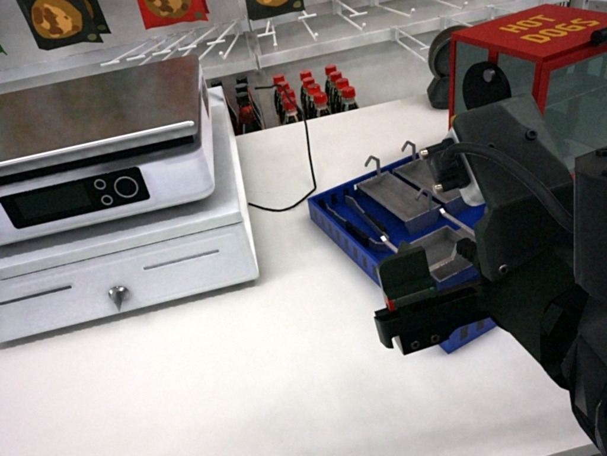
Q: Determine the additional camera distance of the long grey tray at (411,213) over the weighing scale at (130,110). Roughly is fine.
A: 10 cm.
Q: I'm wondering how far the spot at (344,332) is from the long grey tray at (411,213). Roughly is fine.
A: 19 cm.
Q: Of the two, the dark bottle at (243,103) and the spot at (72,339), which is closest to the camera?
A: The spot at (72,339).
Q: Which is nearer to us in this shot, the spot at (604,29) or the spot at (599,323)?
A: The spot at (599,323).
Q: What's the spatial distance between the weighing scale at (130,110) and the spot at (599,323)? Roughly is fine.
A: 47 cm.
